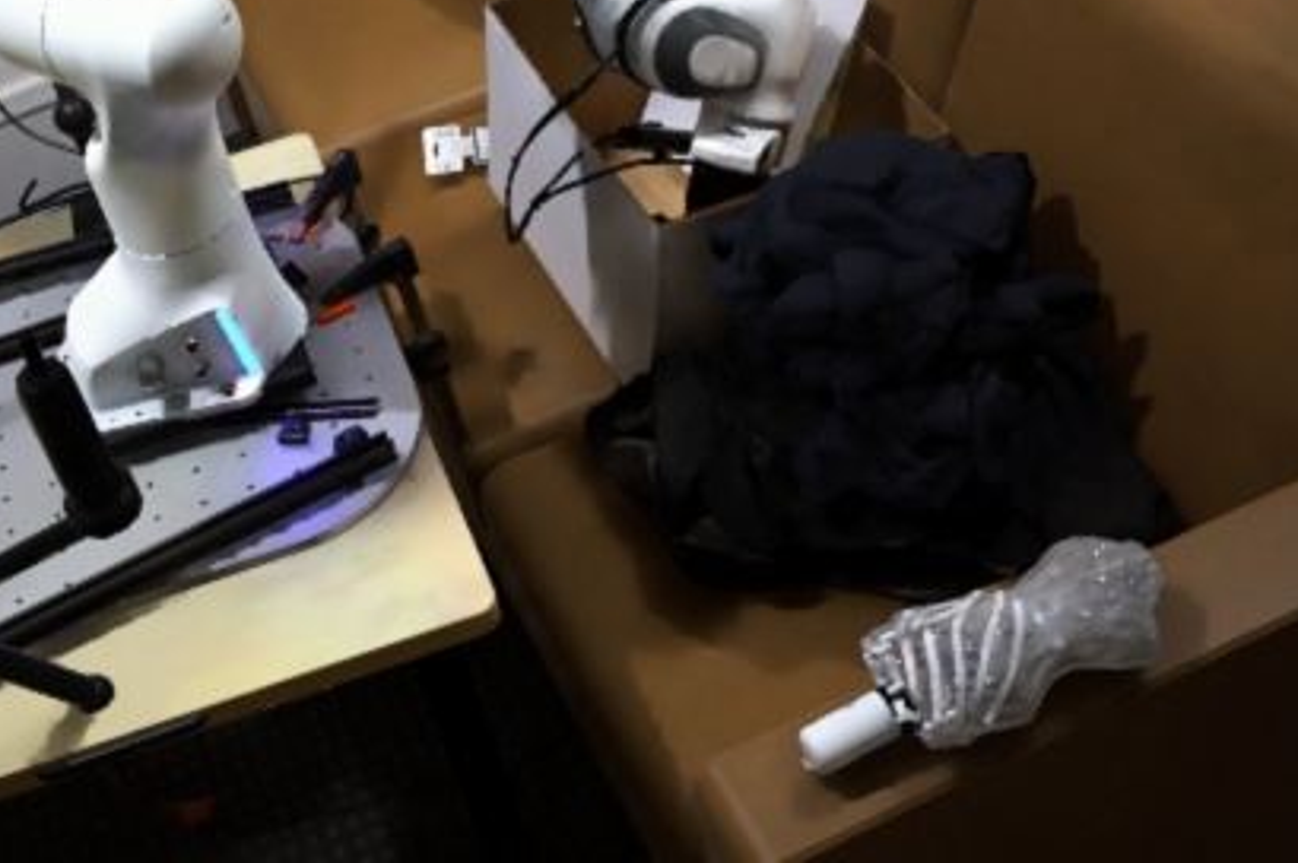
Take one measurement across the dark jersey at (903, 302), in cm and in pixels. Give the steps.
True span: about 30.6 cm
Opposite edges: (878, 500), (924, 139)
Apparent span = sqrt((924 - 878)^2 + (500 - 139)^2) = 364 px
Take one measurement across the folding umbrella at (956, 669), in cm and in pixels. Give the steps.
True span: about 27.0 cm
Opposite edges: (800, 737), (1164, 579)
Apparent span = sqrt((1164 - 800)^2 + (737 - 579)^2) = 397 px
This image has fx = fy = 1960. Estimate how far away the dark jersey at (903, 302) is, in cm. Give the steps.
Distance from the camera = focal length * true span / apparent span = 1960 * 30.6 / 364 = 164.8 cm
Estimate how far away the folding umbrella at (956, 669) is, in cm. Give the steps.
Distance from the camera = focal length * true span / apparent span = 1960 * 27.0 / 397 = 133.3 cm
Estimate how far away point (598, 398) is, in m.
2.025
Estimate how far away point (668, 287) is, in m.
1.844
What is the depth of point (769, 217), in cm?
165.8
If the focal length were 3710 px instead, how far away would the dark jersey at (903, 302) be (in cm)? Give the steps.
Distance from the camera = focal length * true span / apparent span = 3710 * 30.6 / 364 = 311.9 cm
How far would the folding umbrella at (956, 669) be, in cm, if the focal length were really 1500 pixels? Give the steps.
Distance from the camera = focal length * true span / apparent span = 1500 * 27.0 / 397 = 102.0 cm
